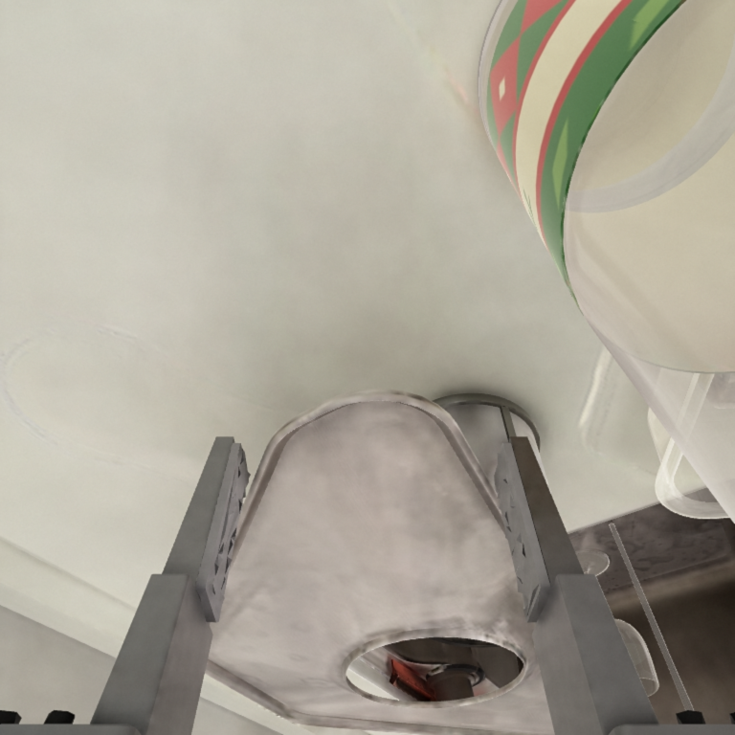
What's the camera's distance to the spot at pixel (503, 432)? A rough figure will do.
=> 26 centimetres.
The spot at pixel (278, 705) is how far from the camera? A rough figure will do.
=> 25 centimetres.
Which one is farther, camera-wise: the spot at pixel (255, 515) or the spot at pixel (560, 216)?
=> The spot at pixel (255, 515).
